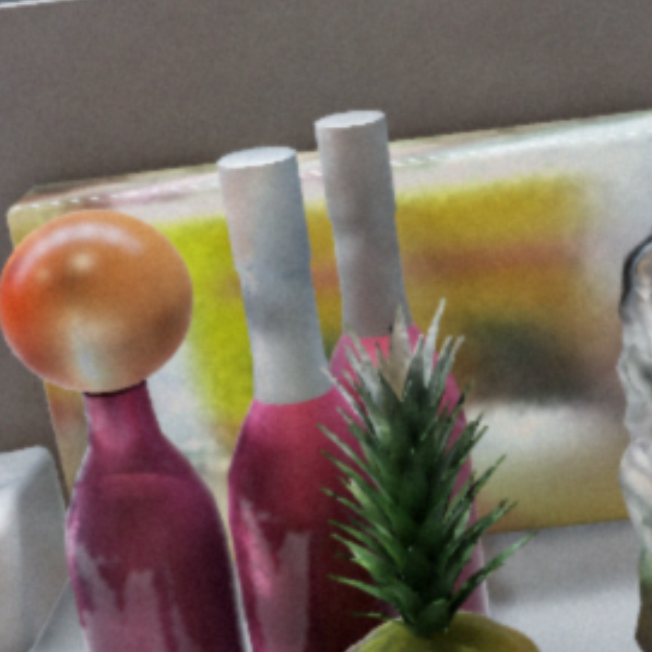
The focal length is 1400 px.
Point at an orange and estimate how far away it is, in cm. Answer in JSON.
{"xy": [54, 313], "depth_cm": 58.1}
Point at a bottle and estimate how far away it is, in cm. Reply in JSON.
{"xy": [135, 581], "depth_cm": 62.8}
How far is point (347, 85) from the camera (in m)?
0.84
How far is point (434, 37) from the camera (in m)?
0.83
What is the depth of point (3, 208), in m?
0.86
